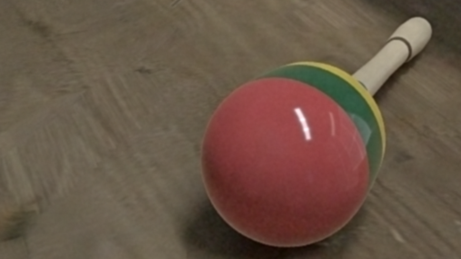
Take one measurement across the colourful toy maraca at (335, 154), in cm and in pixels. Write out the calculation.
Real span ≈ 5.2 cm
Endpoints: (301, 61), (356, 211)
Apparent span = √((356 - 301)² + (211 - 61)²) = 160 px
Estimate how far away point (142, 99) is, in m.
0.337
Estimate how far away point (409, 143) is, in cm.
31.0
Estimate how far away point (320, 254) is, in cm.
25.1
